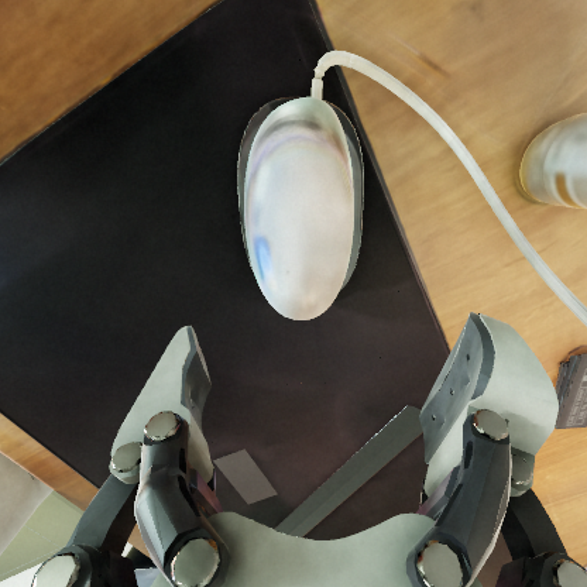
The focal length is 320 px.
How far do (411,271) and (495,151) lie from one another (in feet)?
0.334

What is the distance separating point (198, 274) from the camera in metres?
0.267

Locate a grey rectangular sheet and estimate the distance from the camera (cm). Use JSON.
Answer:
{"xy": [251, 491], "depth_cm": 33.9}

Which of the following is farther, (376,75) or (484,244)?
(484,244)

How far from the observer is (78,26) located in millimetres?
227

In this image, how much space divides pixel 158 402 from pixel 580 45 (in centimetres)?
31.8

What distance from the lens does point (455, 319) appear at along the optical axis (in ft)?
0.879

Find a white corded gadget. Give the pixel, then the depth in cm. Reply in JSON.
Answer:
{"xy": [289, 195], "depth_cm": 13.2}

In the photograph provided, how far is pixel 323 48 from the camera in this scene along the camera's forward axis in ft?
0.712

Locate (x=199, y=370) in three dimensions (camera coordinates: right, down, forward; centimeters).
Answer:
(-3.0, 2.9, 11.0)

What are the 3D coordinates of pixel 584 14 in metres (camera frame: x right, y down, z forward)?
(0.187, -0.172, 0.203)

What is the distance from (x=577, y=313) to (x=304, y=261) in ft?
0.442

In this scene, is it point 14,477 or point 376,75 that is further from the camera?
point 14,477

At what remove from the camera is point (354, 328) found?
273 millimetres

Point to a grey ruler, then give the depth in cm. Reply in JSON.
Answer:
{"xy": [363, 464], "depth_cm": 31.9}

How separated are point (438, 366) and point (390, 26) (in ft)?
0.841

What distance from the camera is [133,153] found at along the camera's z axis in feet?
0.798

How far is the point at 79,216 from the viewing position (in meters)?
0.259

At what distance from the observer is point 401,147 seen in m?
0.232

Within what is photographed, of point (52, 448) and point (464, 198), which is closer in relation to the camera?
point (464, 198)
